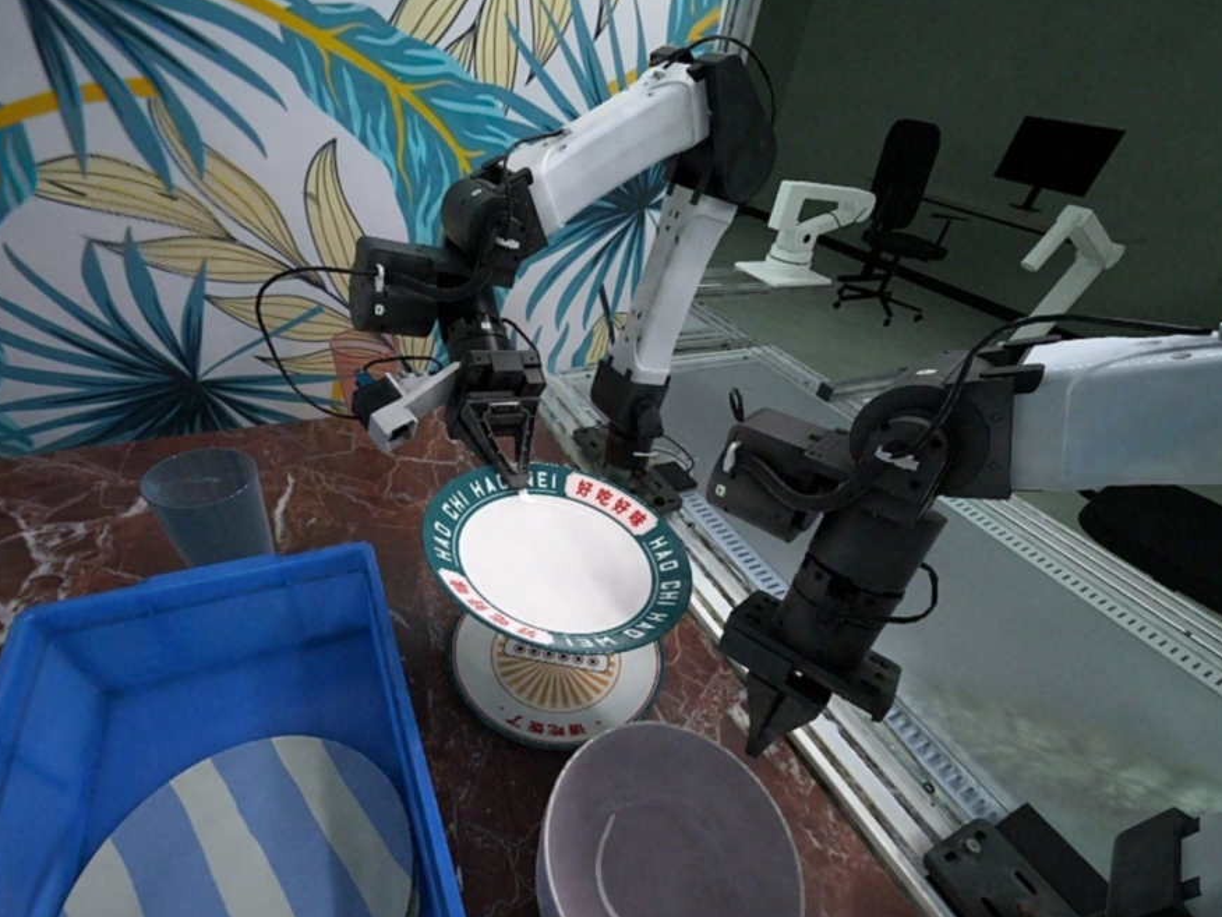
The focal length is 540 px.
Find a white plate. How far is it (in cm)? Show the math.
Pixel: (509, 560)
Endpoints: (425, 515), (689, 602)
Size in the image = √((689 - 425)² + (602 - 515)²) = 278 px
True size ≈ 19.6 cm
Distance = focal length × true size / size in the image = 540 × 19.6 / 278 = 38.1 cm
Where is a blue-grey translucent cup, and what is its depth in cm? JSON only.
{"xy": [222, 480], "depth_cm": 49.8}
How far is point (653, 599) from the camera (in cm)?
39.1
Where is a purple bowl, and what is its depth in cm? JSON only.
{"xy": [723, 909], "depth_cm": 34.4}
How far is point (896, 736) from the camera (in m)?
0.497
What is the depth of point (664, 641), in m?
0.553
